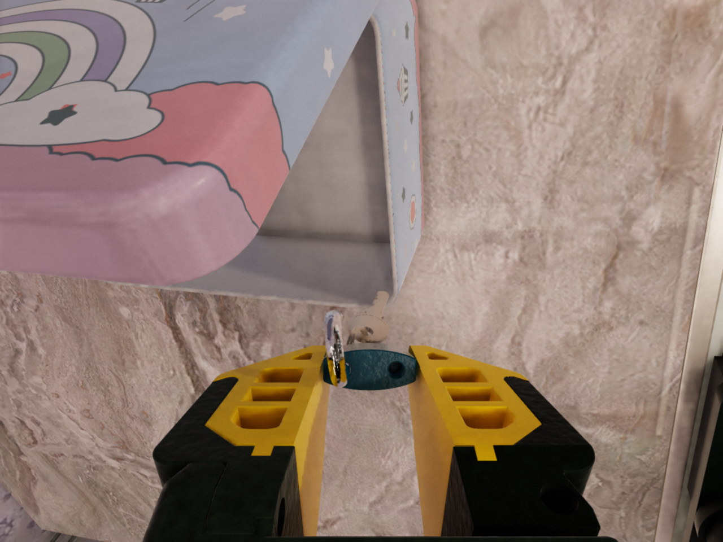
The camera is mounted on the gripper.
Question: Need the camera-distance difference: the point at (x=232, y=51) minus the point at (x=41, y=205).
Answer: ~0.023m

Question: Of the two, the point at (x=161, y=7) and the point at (x=87, y=341), which is closest to the camera?
Answer: the point at (x=161, y=7)

Question: Give me the range from the camera to the dark teal padlock at (x=367, y=362).
Answer: ~0.134m

Question: Give an estimate of the distance between the point at (x=675, y=306) and the dark teal padlock at (x=367, y=362).
Answer: ~0.198m

Question: Let me know the depth of the point at (x=675, y=306).
Answer: ~0.255m

Question: Where along the depth axis is the point at (x=476, y=392), counting from the camera?
Answer: ~0.120m

